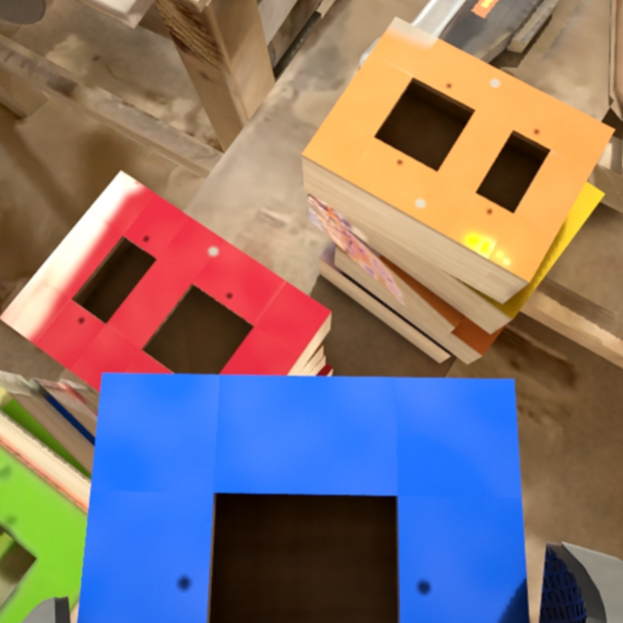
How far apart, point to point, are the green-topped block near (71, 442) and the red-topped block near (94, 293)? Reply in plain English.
The distance separating the green-topped block near (71, 442) and the red-topped block near (94, 293) is roughly 7.2 centimeters.
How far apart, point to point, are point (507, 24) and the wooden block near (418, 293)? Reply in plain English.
The distance separating point (507, 24) and the wooden block near (418, 293) is roughly 27.3 centimeters.
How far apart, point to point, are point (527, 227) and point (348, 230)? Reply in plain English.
The distance separating point (527, 227) and point (348, 230) is roughly 10.8 centimeters.
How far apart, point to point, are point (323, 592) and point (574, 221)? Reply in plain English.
The distance separating point (323, 592) and point (574, 221) is roughly 22.2 centimeters.
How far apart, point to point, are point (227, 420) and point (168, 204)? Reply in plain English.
The distance separating point (227, 420) and point (168, 204) is roughly 15.8 centimeters.
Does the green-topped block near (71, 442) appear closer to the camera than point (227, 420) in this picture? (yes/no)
No.
